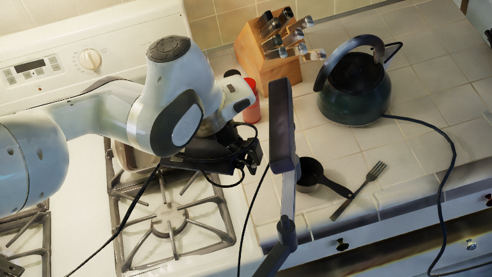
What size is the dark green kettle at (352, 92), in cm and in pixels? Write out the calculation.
Actual size ≈ 22.1 cm
Endpoints: (346, 125), (364, 34)
Size in pixels = √((364 - 346)² + (125 - 34)²) = 93 px
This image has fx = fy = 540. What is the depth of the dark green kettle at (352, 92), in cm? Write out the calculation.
Distance from the camera = focal length × actual size / size in pixels = 540 × 22.1 / 93 = 128.3 cm
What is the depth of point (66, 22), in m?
1.271
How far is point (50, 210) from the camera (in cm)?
126.6
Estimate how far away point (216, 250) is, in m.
1.136
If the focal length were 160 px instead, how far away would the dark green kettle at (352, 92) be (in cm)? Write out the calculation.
Distance from the camera = focal length × actual size / size in pixels = 160 × 22.1 / 93 = 38.0 cm
